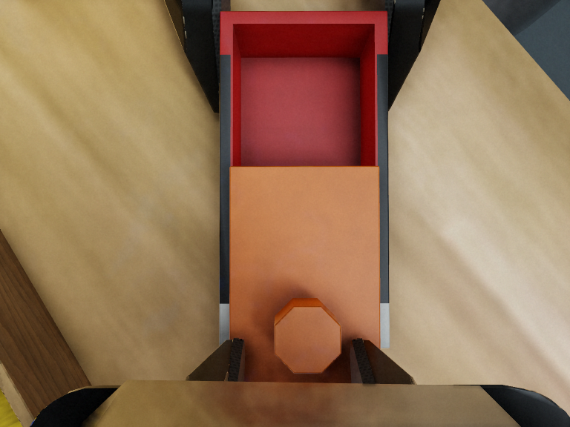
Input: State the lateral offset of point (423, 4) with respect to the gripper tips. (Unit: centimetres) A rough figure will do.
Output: right: 3 cm
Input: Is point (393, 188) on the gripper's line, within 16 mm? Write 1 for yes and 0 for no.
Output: 0
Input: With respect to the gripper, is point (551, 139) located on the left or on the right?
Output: right
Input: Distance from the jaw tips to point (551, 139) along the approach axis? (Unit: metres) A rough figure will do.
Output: 0.06 m
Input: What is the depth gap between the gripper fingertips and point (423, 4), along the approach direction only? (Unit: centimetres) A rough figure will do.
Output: 5 cm
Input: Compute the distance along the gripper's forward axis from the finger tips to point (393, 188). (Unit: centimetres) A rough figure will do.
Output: 5 cm
